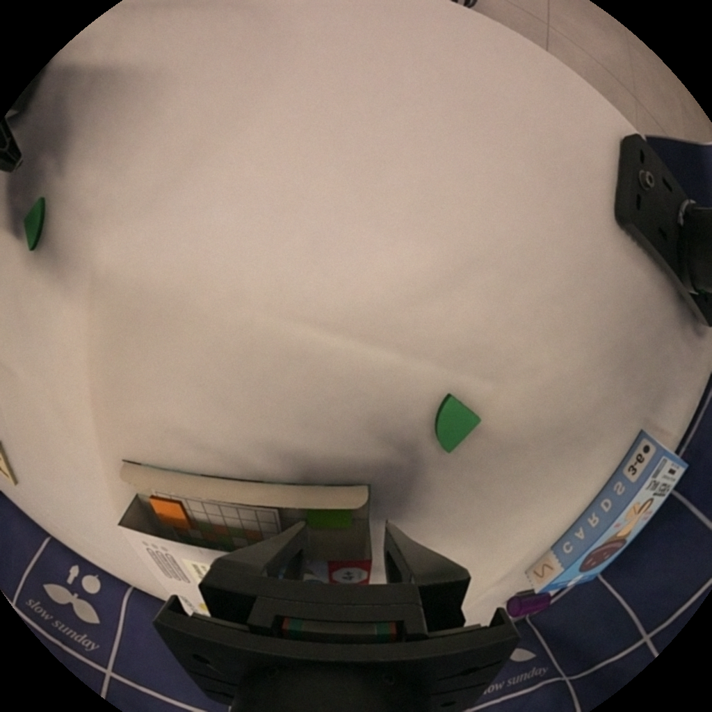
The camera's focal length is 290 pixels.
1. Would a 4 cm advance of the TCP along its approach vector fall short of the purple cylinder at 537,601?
yes
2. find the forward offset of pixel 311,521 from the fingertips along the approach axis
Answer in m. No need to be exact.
0.01 m
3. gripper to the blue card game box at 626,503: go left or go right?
right
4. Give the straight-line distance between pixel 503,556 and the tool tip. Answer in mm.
170 mm
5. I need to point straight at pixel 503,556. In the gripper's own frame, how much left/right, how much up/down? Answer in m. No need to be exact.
right: 0.14 m / down: 0.09 m
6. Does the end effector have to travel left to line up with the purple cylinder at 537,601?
no
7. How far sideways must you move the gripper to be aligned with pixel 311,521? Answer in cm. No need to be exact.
left: 2 cm
